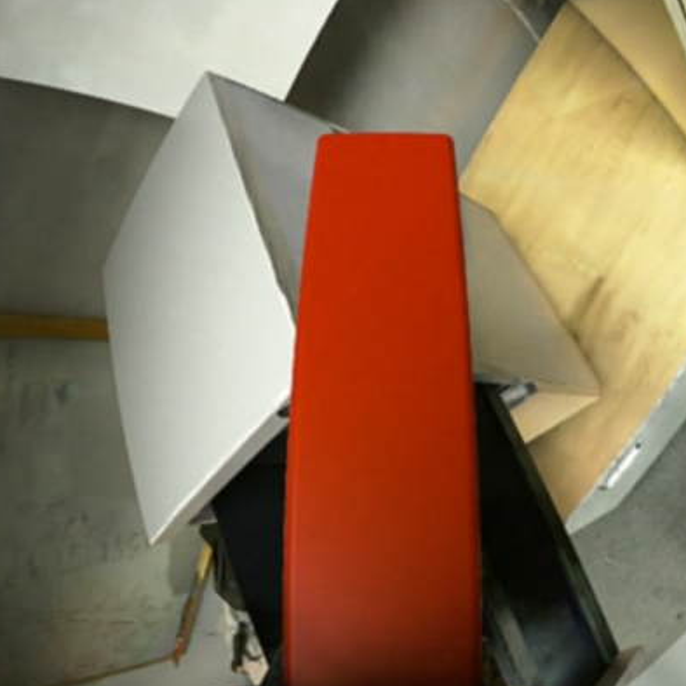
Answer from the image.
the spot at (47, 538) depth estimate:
1.315 m
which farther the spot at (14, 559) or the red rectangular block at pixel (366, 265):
the spot at (14, 559)
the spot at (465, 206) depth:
0.909 m
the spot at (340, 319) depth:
0.113 m
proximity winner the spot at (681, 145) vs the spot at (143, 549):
the spot at (681, 145)
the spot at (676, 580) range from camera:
1.306 m
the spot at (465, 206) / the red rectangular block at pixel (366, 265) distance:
0.856 m
